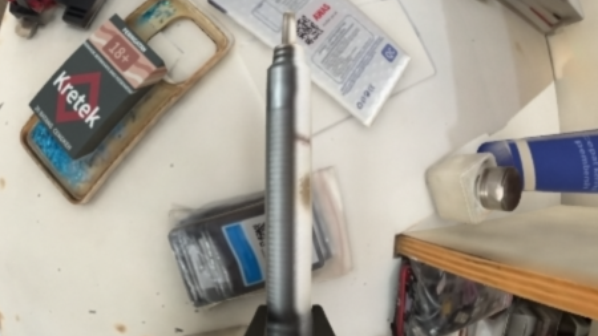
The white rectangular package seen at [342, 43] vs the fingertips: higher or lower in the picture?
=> higher
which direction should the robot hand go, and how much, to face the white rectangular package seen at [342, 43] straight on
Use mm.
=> right 43 mm, up 77 mm
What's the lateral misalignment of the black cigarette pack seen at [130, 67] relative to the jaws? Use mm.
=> left 106 mm
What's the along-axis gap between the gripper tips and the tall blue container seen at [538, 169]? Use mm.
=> approximately 107 mm
